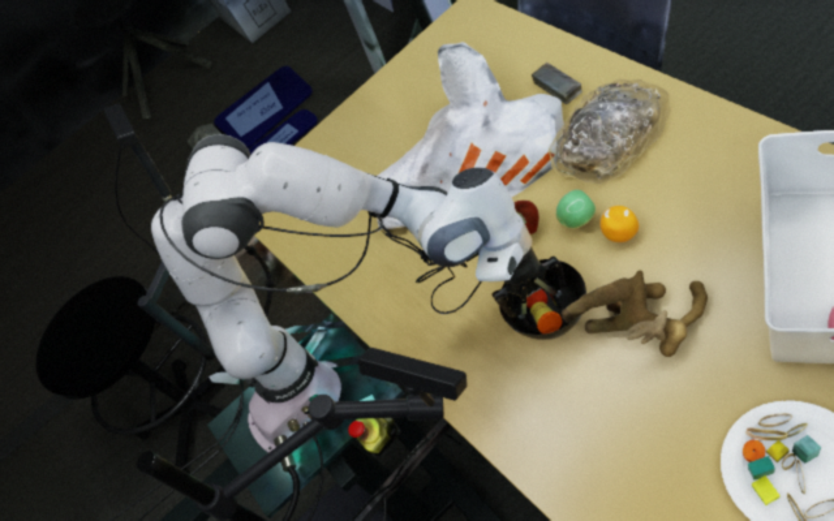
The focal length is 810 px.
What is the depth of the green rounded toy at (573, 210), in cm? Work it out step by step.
Real span ≈ 8.0 cm
Endpoints: (561, 223), (588, 196)
Apparent span = √((588 - 561)² + (223 - 196)²) = 38 px
Depth = focal length · real span / apparent span = 810 · 8.0 / 38 = 170.5 cm
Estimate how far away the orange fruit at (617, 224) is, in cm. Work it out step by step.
Real span ≈ 7.1 cm
Endpoints: (601, 224), (638, 224)
Apparent span = 638 - 601 = 37 px
Depth = focal length · real span / apparent span = 810 · 7.1 / 37 = 155.4 cm
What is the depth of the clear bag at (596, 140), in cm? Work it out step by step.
Real span ≈ 28.8 cm
Endpoints: (562, 175), (653, 84)
Apparent span = √((653 - 562)² + (175 - 84)²) = 129 px
Depth = focal length · real span / apparent span = 810 · 28.8 / 129 = 180.8 cm
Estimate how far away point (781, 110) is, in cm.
289.0
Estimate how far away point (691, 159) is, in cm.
168.0
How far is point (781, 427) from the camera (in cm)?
132.3
